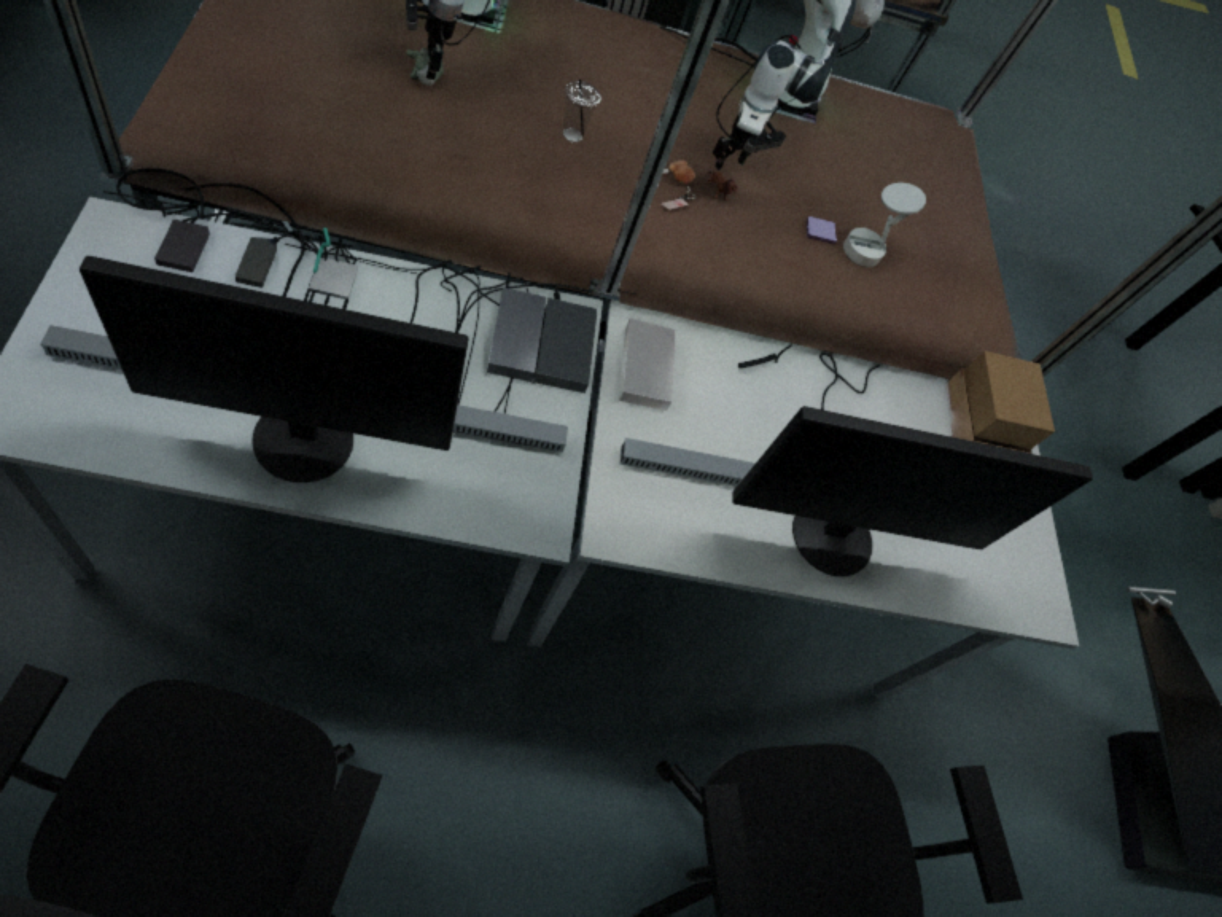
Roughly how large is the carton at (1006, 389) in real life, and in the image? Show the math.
Physical span ~ 23.5 cm
Edge pixels: (1001, 355), (1016, 445)
Span in the image = sqrt((1016 - 1001)**2 + (445 - 355)**2) = 91 px
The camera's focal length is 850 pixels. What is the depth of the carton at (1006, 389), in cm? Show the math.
Distance from the camera = focal length * physical span / span in the image = 850 * 23.5 / 91 = 219.5 cm
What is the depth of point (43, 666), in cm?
211.0
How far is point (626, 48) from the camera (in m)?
2.67
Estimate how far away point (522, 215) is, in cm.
222.1
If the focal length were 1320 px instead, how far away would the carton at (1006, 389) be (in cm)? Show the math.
Distance from the camera = focal length * physical span / span in the image = 1320 * 23.5 / 91 = 340.9 cm
